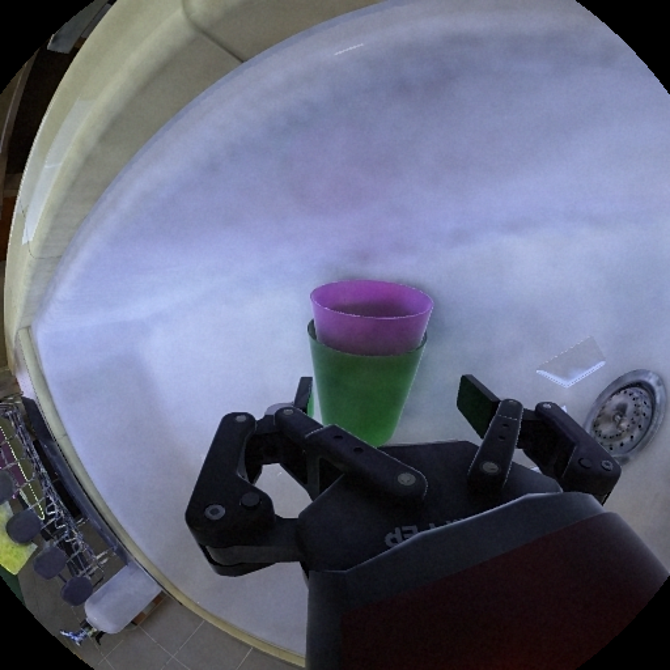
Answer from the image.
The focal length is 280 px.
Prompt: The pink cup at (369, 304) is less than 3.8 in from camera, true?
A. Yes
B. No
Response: B. No

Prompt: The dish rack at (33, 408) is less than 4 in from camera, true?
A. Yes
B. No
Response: B. No

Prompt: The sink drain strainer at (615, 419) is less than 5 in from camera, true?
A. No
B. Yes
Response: A. No

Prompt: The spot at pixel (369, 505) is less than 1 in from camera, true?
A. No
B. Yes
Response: A. No

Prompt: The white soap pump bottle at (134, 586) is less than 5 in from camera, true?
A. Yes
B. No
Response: B. No

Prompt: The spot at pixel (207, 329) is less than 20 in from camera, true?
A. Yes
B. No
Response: A. Yes

